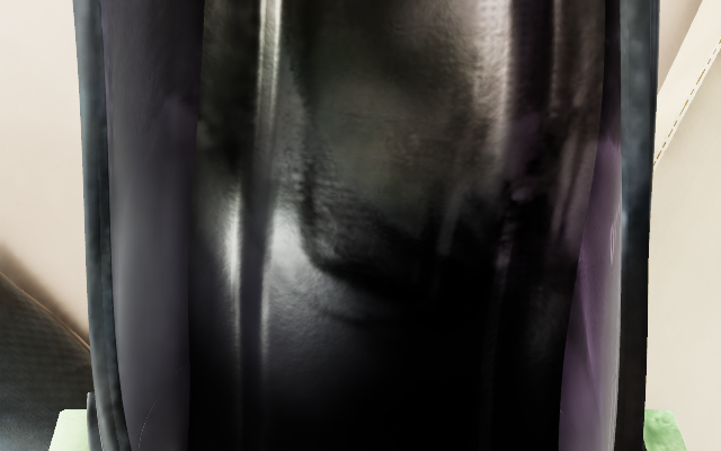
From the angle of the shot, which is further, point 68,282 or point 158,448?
point 68,282

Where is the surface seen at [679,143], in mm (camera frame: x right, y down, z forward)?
(109, -28, 266)

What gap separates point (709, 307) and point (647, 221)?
193mm

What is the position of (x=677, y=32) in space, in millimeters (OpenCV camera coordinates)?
(120, -73, 294)

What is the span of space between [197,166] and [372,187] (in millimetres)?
33

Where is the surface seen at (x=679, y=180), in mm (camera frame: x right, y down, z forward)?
(108, -15, 262)

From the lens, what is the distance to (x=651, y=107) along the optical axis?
9.2 centimetres

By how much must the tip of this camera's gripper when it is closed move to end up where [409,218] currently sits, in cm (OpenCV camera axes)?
(0.7, -3.2, 0.3)

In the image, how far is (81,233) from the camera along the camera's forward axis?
349 mm

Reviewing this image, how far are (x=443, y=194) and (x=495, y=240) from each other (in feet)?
0.042

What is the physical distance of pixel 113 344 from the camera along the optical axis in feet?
0.286

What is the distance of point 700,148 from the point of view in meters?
0.266

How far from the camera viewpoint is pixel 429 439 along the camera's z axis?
0.159m

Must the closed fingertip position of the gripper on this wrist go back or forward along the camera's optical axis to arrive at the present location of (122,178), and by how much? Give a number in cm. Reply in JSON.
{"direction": "back", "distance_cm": 3.3}

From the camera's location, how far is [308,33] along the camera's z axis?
0.422 ft

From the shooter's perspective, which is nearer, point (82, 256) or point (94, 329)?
point (94, 329)

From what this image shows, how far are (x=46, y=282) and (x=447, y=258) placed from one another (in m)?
0.270

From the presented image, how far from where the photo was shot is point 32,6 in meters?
0.329

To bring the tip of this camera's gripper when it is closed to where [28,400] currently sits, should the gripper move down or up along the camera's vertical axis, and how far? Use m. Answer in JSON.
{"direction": "down", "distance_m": 0.041}

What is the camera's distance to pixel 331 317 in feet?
0.488

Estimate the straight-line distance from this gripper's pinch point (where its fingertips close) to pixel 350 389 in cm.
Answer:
2.2

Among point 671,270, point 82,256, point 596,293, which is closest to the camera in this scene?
point 596,293

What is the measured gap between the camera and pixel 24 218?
351 millimetres

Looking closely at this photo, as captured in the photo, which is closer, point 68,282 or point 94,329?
point 94,329

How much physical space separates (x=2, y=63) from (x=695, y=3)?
285 millimetres

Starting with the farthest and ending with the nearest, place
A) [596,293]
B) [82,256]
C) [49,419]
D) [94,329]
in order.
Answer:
[82,256]
[49,419]
[596,293]
[94,329]
